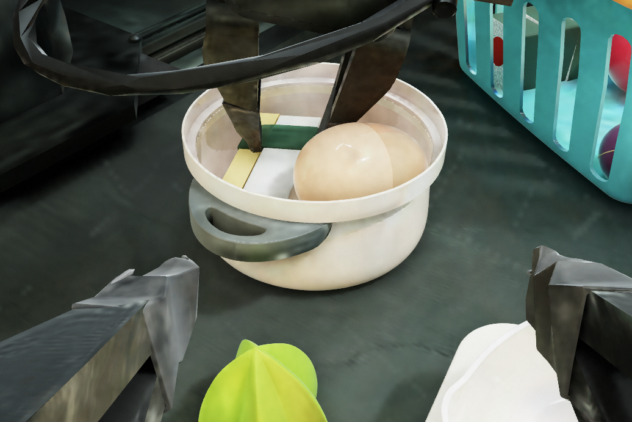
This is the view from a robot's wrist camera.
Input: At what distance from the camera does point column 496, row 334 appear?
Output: approximately 24.8 cm
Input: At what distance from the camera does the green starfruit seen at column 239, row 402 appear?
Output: approximately 23.8 cm
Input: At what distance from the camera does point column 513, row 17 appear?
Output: approximately 37.4 cm
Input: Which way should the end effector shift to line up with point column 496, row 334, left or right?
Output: right
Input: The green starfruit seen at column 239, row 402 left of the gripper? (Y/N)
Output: Y
